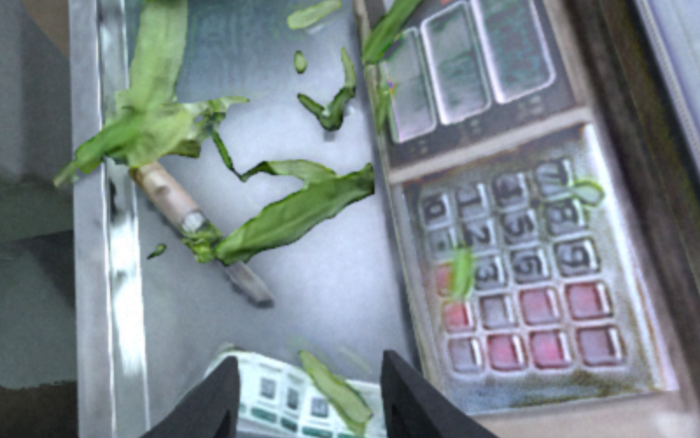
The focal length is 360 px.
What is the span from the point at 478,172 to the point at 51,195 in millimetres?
341

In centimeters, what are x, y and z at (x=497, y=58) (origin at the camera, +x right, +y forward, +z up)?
(7.8, 23.0, 8.7)

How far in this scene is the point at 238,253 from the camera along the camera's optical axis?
9.02 inches

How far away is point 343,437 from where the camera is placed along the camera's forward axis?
213 mm

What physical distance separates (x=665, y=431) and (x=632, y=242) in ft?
0.270

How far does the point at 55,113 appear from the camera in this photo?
0.310m

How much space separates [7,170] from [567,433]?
15.13 inches

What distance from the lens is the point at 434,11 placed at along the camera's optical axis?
254mm

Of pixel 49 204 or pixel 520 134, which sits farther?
pixel 49 204

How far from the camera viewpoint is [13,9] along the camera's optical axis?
28.6 centimetres

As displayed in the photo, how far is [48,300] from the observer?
51.0cm

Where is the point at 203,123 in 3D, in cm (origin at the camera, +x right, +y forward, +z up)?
(-11.2, 26.4, 6.9)

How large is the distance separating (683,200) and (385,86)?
0.162m

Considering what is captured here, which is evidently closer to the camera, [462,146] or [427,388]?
[427,388]

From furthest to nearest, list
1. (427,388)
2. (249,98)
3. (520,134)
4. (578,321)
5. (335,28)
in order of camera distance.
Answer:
1. (335,28)
2. (249,98)
3. (520,134)
4. (578,321)
5. (427,388)

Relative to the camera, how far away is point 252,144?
0.270 m

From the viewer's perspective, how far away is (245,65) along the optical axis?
290mm

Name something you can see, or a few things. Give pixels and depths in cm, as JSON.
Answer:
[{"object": "loose leaf", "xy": [163, 123], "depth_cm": 22.9}]
